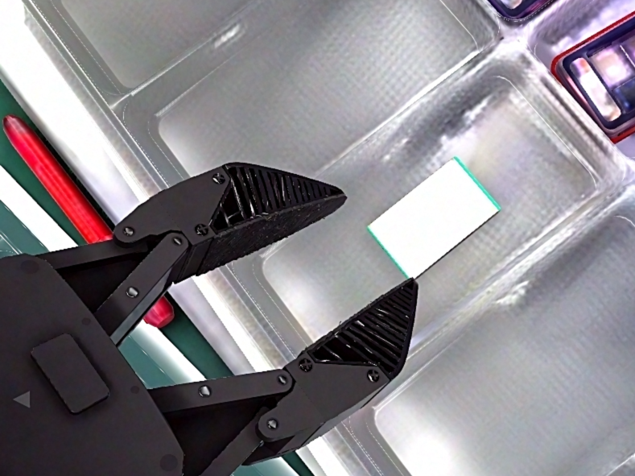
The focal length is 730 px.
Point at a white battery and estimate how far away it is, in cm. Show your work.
Location: (443, 215)
Edges: (388, 255), (478, 182)
Span in pixels = sqrt((478 - 388)^2 + (255 - 182)^2) = 116 px
True span ≈ 5.6 cm
Distance = focal length * true span / span in pixels = 730 * 5.6 / 116 = 35.2 cm
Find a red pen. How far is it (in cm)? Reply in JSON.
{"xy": [49, 172], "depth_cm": 39.4}
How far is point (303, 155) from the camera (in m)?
0.365
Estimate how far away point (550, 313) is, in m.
0.346
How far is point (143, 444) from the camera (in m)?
0.191
